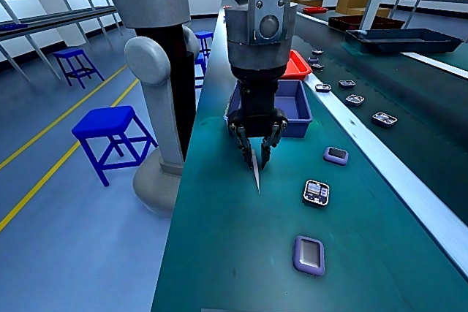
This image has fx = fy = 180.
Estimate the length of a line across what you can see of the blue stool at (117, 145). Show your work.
Actual size ≈ 44.7 cm
Edge pixels: (94, 109), (131, 166)
Size in pixels = sqrt((131 - 94)^2 + (166 - 109)^2) = 68 px
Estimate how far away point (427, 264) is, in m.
0.231
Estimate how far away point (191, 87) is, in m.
0.776
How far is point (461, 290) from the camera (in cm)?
21.1
